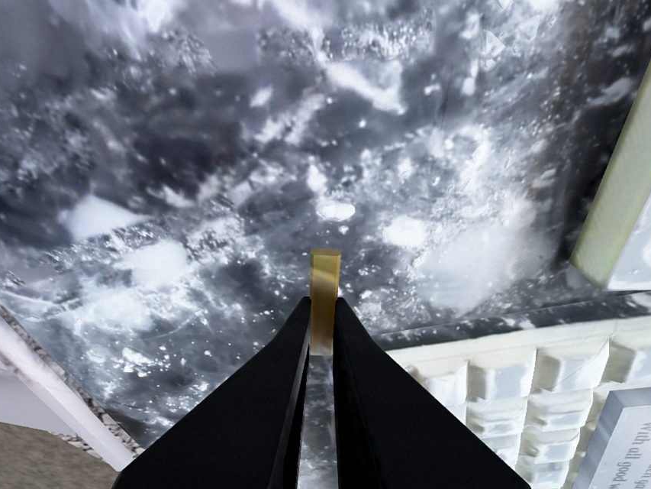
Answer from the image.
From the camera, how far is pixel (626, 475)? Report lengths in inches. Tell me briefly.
The z-distance from the camera to pixel (626, 475) is 7.5 inches.
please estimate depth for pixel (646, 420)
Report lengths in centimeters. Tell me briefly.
The camera sees pixel (646, 420) at a depth of 16.2 centimeters.
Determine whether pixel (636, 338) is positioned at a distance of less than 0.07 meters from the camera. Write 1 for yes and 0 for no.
0
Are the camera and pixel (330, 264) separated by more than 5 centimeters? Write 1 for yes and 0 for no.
1
